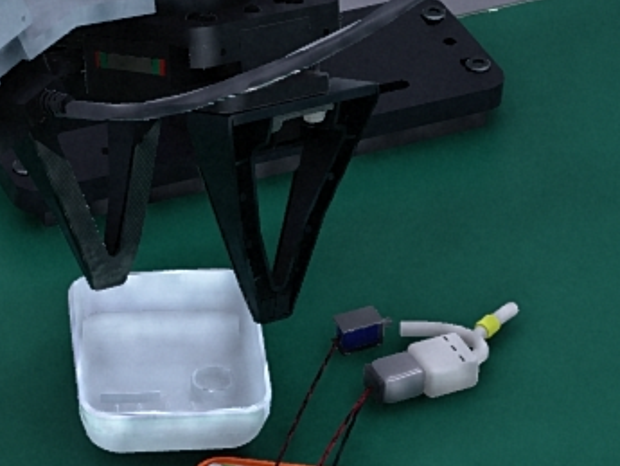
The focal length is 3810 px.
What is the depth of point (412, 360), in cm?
131.7
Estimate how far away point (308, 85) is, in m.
1.210
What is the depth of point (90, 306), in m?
1.338
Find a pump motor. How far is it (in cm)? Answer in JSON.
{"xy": [453, 367], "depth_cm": 131.5}
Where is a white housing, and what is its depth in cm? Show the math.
Position in the image: (155, 393)
Endpoints: (75, 366), (265, 354)
Span in the image = sqrt((265 - 75)^2 + (366 - 354)^2) = 190 px
Actual span ≈ 6.6 cm
Depth = focal length * actual span / span in the image = 3810 * 6.6 / 190 = 132.3 cm
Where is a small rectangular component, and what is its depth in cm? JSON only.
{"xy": [363, 328], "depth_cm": 133.7}
